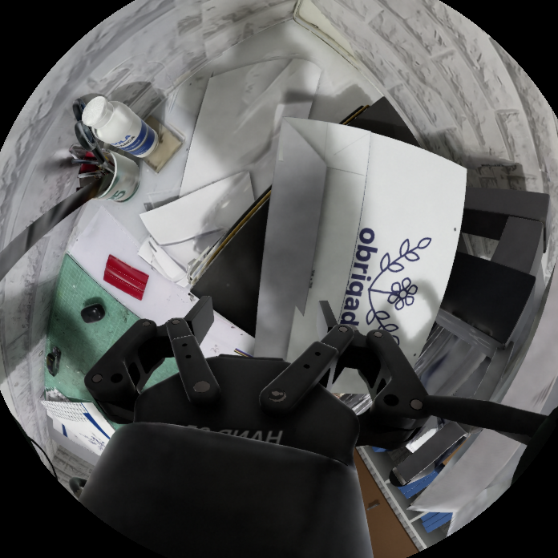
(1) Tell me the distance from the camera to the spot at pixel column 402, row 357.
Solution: 81 millimeters.
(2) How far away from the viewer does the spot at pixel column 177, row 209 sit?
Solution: 336 millimeters.
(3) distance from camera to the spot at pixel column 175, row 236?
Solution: 350 millimeters.
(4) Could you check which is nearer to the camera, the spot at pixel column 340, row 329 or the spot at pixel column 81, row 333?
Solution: The spot at pixel column 340, row 329.
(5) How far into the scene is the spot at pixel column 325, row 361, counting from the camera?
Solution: 79 millimeters.
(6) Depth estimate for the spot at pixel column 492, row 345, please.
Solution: 169 millimeters.
